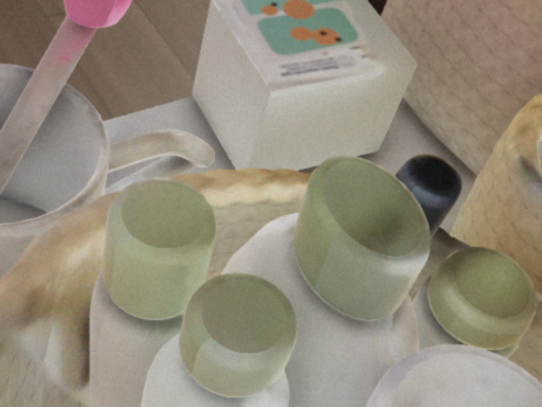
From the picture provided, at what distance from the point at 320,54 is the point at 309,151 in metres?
0.043

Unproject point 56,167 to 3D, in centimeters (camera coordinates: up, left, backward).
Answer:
(1.3, 7.6, -30.4)

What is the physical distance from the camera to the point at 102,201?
9.48 inches

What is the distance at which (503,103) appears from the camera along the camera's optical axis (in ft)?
1.199

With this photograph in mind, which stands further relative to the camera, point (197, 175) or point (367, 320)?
point (197, 175)

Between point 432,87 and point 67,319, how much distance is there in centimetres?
22.1

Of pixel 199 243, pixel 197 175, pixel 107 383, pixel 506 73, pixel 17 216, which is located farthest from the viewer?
pixel 506 73

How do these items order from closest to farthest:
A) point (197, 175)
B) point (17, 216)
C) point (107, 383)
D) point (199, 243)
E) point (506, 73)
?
point (199, 243) < point (107, 383) < point (197, 175) < point (17, 216) < point (506, 73)

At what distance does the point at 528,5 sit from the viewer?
1.128 feet

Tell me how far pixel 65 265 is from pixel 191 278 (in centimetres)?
5.5

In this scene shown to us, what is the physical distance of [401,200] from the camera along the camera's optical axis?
189mm

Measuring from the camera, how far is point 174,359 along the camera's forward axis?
175 millimetres

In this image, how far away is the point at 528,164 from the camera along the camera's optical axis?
0.872 feet

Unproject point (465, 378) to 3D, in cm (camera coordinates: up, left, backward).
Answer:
(-3.0, -3.3, -14.5)

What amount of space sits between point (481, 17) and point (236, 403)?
247 mm

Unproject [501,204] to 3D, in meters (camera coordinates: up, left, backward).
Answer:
(0.000, -0.074, -0.274)

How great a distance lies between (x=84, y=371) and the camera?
25.6 cm

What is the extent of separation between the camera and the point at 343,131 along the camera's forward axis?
1.189 ft

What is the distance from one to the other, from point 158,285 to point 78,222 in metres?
0.057

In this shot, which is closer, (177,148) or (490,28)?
(177,148)

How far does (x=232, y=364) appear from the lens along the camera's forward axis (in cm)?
15.6

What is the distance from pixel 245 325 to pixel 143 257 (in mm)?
31
